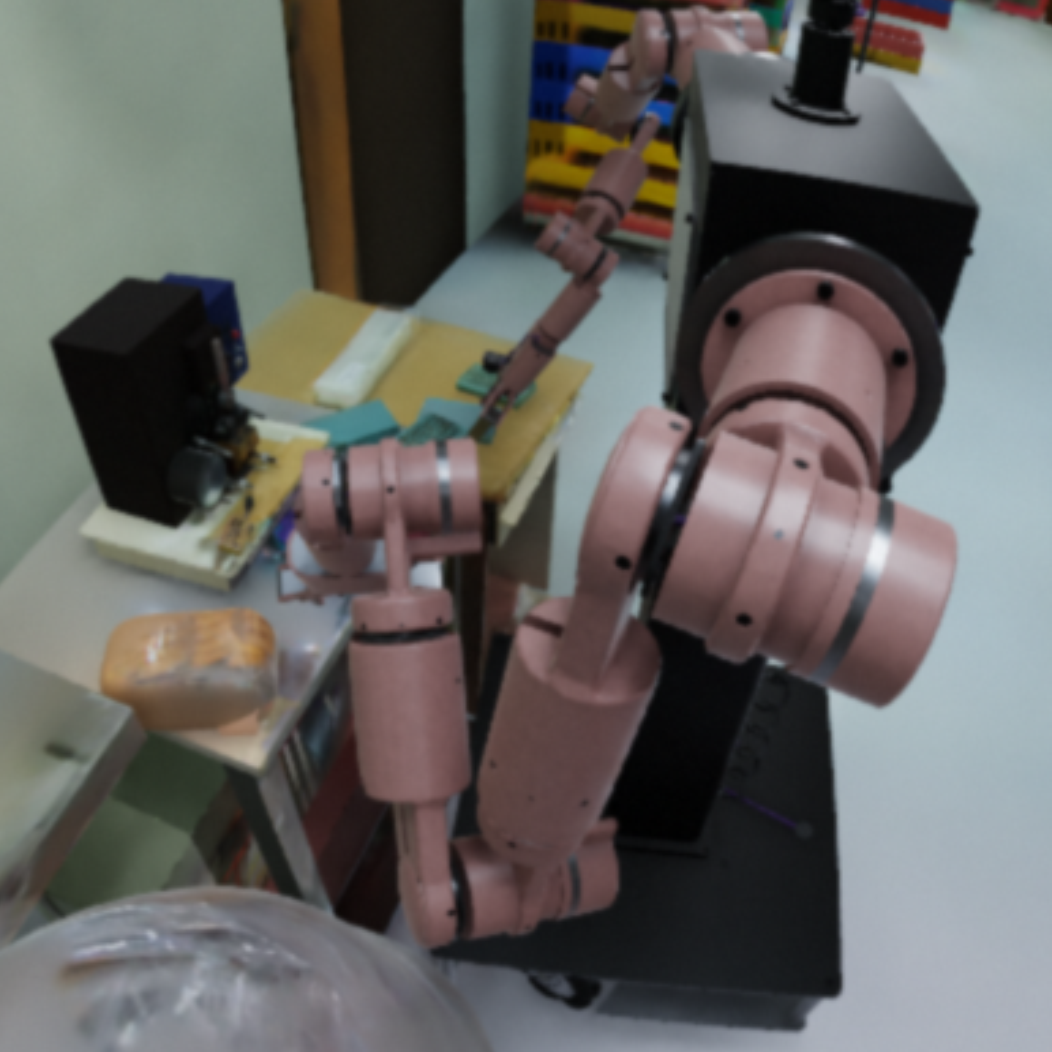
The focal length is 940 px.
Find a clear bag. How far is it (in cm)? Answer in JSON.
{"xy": [181, 677], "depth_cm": 86.0}
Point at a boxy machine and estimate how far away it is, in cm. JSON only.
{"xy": [181, 459], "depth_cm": 98.1}
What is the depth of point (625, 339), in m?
2.786
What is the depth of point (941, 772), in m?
1.728
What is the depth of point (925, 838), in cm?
163.2
